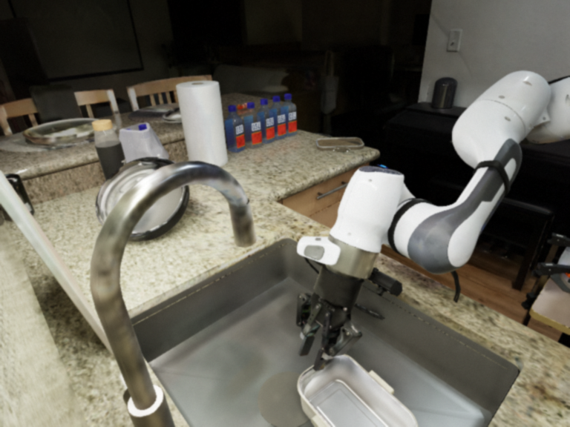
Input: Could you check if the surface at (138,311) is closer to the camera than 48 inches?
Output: yes
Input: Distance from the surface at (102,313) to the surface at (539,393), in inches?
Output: 22.0
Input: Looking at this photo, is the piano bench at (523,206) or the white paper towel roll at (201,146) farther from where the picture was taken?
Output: piano bench
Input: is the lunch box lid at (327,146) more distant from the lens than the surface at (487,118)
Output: yes
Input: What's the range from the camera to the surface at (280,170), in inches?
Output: 48.3
